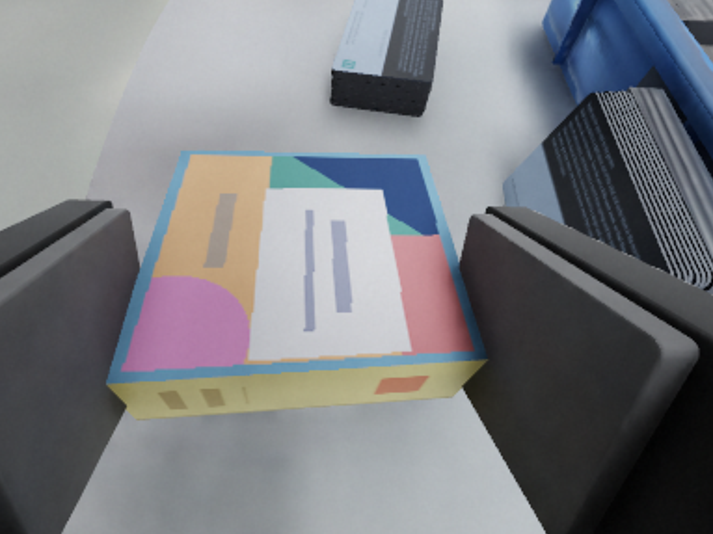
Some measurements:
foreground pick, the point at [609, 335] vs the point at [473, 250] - the point at [609, 335]
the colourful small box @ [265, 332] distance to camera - 2.2 inches
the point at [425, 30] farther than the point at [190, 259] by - 7.0 inches
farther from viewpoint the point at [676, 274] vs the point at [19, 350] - the point at [676, 274]
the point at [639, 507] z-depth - 1.5 inches
